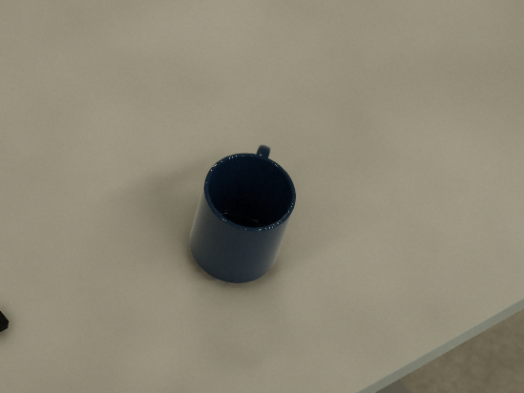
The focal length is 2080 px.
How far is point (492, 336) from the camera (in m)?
2.723
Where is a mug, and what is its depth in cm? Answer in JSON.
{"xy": [254, 217], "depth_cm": 187.2}
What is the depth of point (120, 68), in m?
1.942
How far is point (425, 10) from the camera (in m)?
2.051
